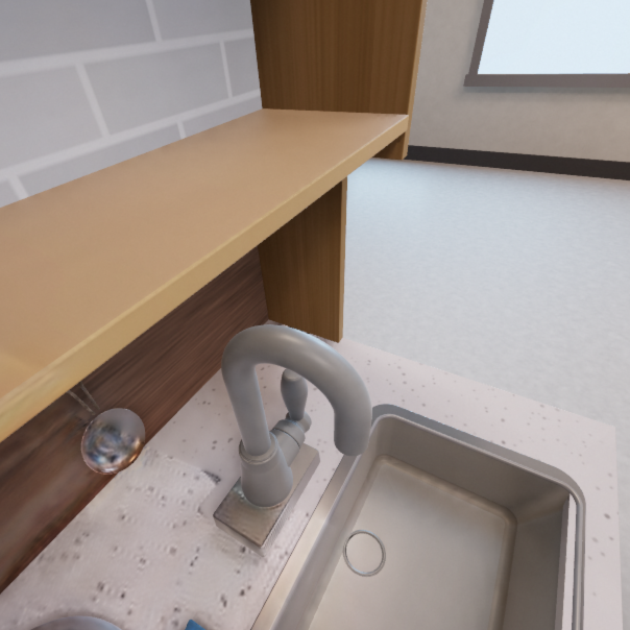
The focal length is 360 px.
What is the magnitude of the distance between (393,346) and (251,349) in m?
1.181

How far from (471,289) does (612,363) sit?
1.771 feet

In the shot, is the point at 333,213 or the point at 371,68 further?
the point at 333,213

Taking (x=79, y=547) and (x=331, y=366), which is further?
(x=79, y=547)

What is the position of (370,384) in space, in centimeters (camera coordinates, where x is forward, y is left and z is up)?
(38.6, -6.0, -7.9)

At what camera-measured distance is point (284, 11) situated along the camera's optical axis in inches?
10.78

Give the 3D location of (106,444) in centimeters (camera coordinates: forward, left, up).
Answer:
(27.6, 17.2, -10.9)

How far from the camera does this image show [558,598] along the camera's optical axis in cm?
24.0

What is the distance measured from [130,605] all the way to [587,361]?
1.429 meters

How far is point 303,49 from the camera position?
281mm

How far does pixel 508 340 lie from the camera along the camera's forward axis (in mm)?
1309

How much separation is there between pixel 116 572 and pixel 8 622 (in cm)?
7.3

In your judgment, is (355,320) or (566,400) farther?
(355,320)

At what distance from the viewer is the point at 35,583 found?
239 mm

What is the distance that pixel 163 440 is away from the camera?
1.100 feet

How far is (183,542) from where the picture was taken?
26.1 cm

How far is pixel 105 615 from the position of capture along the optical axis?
0.224 m

